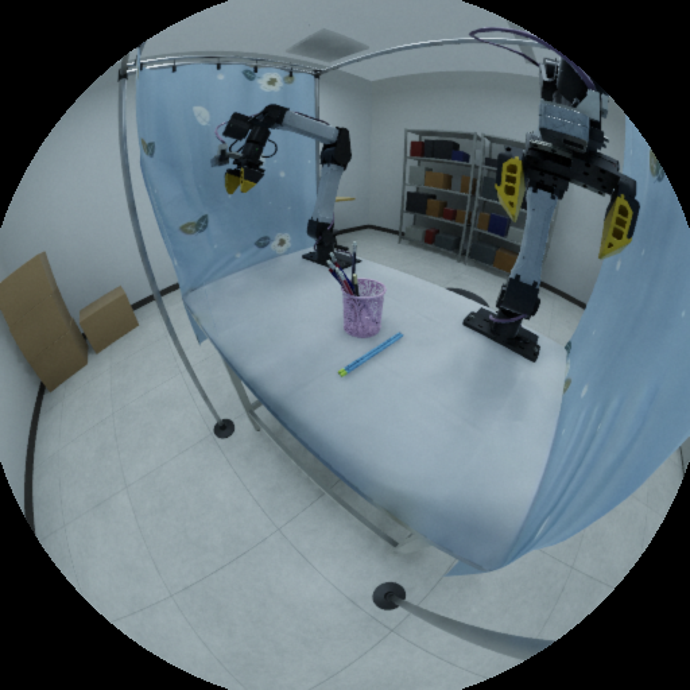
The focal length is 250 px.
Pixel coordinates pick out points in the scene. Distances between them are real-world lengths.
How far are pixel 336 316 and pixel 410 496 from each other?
412 millimetres

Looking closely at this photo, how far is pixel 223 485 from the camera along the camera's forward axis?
89.7 cm

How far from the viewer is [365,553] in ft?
2.320

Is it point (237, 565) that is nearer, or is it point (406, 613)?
point (406, 613)

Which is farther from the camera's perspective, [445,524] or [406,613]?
[406,613]

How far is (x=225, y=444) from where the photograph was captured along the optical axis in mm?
1067

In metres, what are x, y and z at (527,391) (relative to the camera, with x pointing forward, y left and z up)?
(0.381, -0.345, -0.088)

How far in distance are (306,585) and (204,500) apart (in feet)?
1.839

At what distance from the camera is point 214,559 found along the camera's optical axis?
628mm

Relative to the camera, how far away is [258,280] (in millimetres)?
739

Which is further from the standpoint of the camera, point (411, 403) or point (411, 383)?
point (411, 383)

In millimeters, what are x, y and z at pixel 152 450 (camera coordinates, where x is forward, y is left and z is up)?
(974, 1020, -562)

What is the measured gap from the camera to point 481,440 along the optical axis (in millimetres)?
316

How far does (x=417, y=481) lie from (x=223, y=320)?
0.541 m

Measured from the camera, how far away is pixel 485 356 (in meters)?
0.460

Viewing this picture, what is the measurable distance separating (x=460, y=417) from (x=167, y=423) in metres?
1.445

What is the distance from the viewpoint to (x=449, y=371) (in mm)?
430
